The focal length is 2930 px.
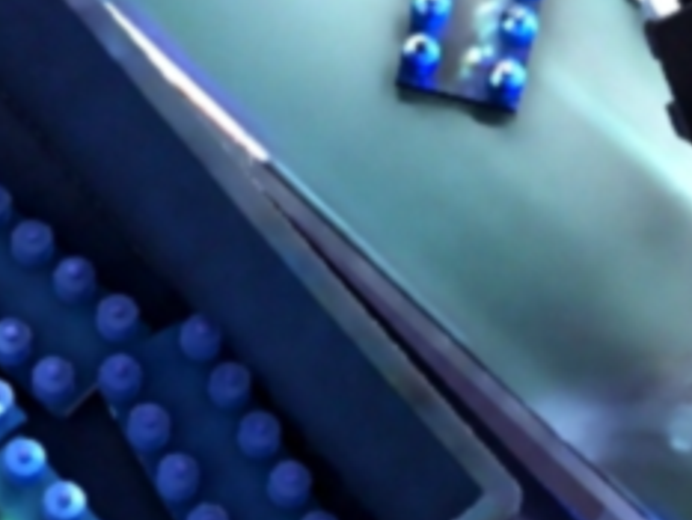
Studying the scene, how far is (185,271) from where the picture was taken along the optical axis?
4.570 ft

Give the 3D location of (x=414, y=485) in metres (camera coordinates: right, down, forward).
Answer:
(0.031, 0.101, 1.317)

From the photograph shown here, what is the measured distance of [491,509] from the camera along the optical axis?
1256 mm

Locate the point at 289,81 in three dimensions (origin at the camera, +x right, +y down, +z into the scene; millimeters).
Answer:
(-28, -89, 1464)

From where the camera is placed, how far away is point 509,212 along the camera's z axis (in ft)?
4.747

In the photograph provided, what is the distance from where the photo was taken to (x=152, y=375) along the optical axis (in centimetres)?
139.3

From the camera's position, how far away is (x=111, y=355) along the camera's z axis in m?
1.395

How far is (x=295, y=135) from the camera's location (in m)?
1.452

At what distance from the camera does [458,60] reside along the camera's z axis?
1470 mm

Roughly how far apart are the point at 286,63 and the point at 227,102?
3.7cm

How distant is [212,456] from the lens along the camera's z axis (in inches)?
54.31

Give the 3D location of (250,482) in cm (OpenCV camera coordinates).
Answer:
(-4.4, 10.4, 137.6)

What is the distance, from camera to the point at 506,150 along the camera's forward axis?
146.1 cm
